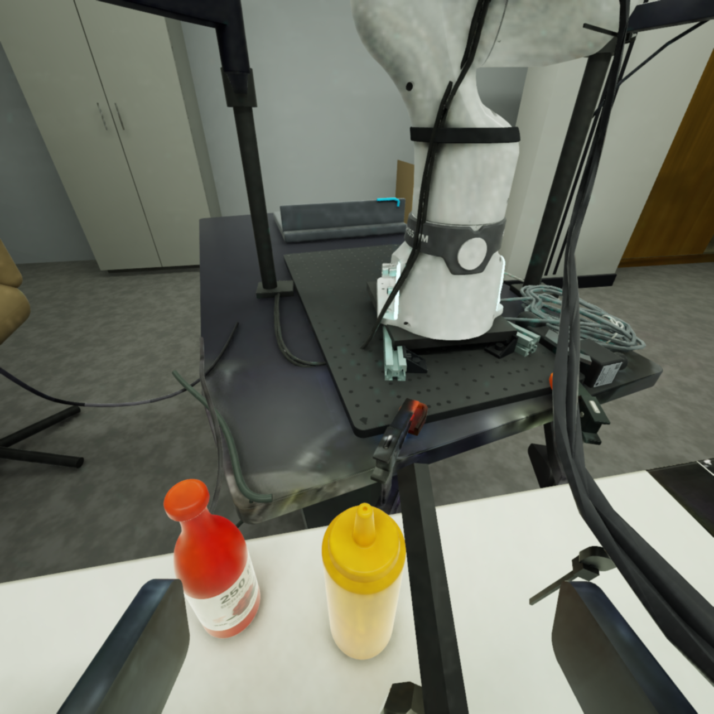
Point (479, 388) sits 410 millimetres from the camera.
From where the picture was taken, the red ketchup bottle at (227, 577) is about 156 millimetres away.
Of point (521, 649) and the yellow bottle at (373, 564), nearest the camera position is the yellow bottle at (373, 564).
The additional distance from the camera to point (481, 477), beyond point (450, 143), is 833 millimetres.
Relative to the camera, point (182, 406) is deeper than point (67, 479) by 298 millimetres.
